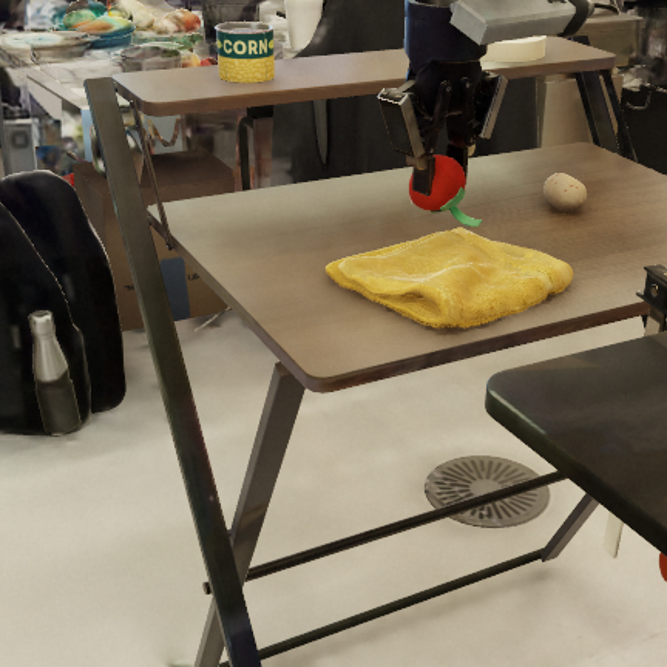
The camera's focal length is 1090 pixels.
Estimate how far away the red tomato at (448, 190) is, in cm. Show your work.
Physical size ~ 4.7 cm
Edge pixels: (441, 211), (458, 163)
Apparent size = sqrt((458 - 441)**2 + (211 - 163)**2) = 51 px
Depth = focal length * physical size / apparent size = 1090 * 4.7 / 51 = 100.5 cm
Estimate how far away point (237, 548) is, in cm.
119.4
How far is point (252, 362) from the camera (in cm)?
239.9
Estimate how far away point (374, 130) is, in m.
2.20
